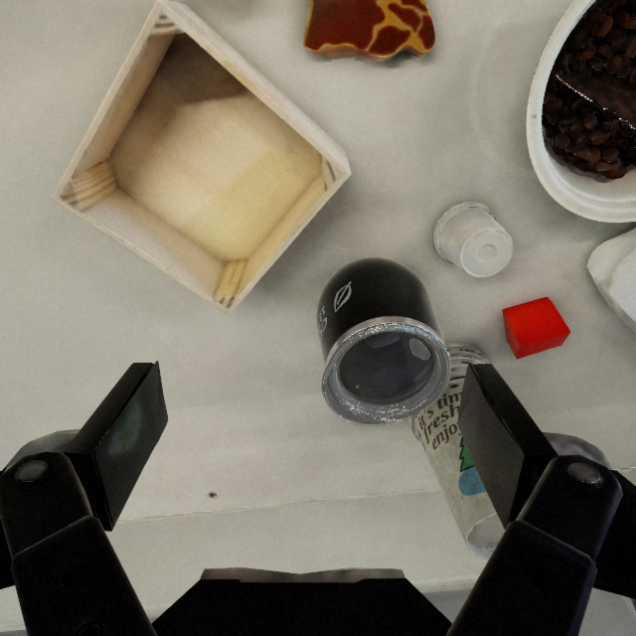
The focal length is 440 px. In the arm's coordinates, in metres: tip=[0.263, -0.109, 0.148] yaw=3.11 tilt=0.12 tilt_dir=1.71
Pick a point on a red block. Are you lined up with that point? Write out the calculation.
Red block: pixel (549, 327)
Going straight down, the gripper lands at: (309, 183)
Error right in the picture ≈ 0.199 m
Error up in the picture ≈ -0.113 m
Picture right, in the arm's axes = (cos(yaw), sin(yaw)) = (cos(3.11), sin(3.11)) = (-1.000, 0.032)
Picture up, in the arm's axes = (-sin(yaw), cos(yaw)) = (-0.032, -1.000)
Move = error right · picture right + error up · picture up = 0.199 · (-1.000, 0.032) + (-0.113) · (-0.032, -1.000) = (-0.195, 0.119) m
Goal = tip + move = (0.263, -0.109) + (-0.195, 0.119) = (0.068, 0.010) m
Distance to move = √((-0.195)² + 0.119²) = 0.228 m
Lined up (within 0.02 m)? 0.228 ≥ 0.02, so no
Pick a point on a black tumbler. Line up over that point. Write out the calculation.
Black tumbler: pixel (381, 358)
Going straight down, the gripper lands at: (309, 183)
Error right in the picture ≈ 0.046 m
Error up in the picture ≈ -0.085 m
Picture right, in the arm's axes = (cos(yaw), sin(yaw)) = (cos(3.11), sin(3.11)) = (-1.000, 0.032)
Picture up, in the arm's axes = (-sin(yaw), cos(yaw)) = (-0.032, -1.000)
Move = error right · picture right + error up · picture up = 0.046 · (-1.000, 0.032) + (-0.085) · (-0.032, -1.000) = (-0.043, 0.086) m
Goal = tip + move = (0.263, -0.109) + (-0.043, 0.086) = (0.220, -0.023) m
Distance to move = √((-0.043)² + 0.086²) = 0.096 m
Lined up before the move (within 0.02 m)? 0.096 ≥ 0.02, so no
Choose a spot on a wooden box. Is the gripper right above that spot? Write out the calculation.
Wooden box: pixel (206, 150)
Going straight down, the gripper lands at: (309, 183)
Error right in the picture ≈ -0.074 m
Error up in the picture ≈ 0.023 m
Picture right, in the arm's axes = (cos(yaw), sin(yaw)) = (cos(3.11), sin(3.11)) = (-1.000, 0.032)
Picture up, in the arm's axes = (-sin(yaw), cos(yaw)) = (-0.032, -1.000)
Move = error right · picture right + error up · picture up = -0.074 · (-1.000, 0.032) + 0.023 · (-0.032, -1.000) = (0.073, -0.025) m
Goal = tip + move = (0.263, -0.109) + (0.073, -0.025) = (0.336, -0.134) m
Distance to move = √(0.073² + (-0.025)²) = 0.077 m
Lined up (within 0.02 m)? 0.077 ≥ 0.02, so no
